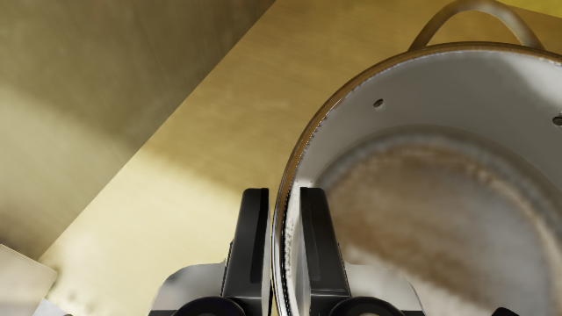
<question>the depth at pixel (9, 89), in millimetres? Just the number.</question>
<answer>135</answer>
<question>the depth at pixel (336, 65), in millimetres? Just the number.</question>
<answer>267</answer>
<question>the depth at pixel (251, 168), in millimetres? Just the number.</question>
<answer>213</answer>
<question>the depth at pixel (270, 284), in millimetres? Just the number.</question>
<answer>82</answer>
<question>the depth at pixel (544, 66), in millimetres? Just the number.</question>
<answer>106</answer>
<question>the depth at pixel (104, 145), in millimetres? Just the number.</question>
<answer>193</answer>
